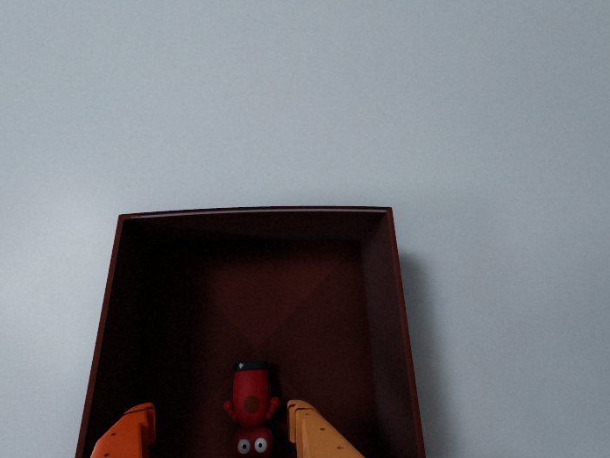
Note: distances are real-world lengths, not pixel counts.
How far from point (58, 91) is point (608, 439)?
366mm

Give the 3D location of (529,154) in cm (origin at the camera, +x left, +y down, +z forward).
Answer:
(-14.1, -4.8, 23.4)

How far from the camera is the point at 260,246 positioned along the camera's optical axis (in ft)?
0.645

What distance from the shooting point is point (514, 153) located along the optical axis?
233 millimetres

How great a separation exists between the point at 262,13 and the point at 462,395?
0.909ft

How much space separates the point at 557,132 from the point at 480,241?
99mm

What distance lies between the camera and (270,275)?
0.192m

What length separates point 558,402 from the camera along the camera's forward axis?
187mm

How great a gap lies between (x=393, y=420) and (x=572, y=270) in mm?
139

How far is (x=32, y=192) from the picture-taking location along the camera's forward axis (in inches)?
7.75

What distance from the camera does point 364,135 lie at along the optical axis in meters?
0.229

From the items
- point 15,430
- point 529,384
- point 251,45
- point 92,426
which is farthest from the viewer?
point 251,45

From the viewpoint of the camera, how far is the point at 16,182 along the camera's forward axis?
0.649 feet

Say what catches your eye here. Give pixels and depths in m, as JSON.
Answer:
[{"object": "red minifigure", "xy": [253, 399], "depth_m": 0.158}]

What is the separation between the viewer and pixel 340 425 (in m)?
0.172

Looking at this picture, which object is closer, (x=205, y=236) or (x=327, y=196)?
(x=205, y=236)

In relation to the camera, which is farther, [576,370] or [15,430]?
[576,370]

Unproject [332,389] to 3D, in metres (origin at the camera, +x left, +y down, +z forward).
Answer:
(-0.012, 0.078, 0.177)
